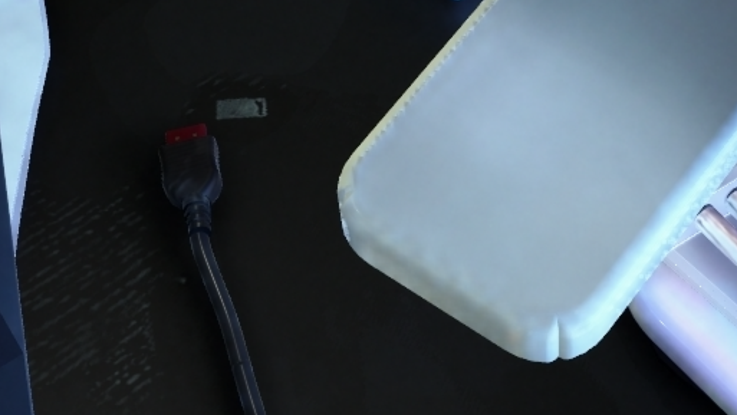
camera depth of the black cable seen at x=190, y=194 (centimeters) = 75.1
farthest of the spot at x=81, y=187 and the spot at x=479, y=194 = spot at x=81, y=187
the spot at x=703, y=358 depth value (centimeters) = 71.1
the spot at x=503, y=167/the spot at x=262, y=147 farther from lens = spot at x=262, y=147
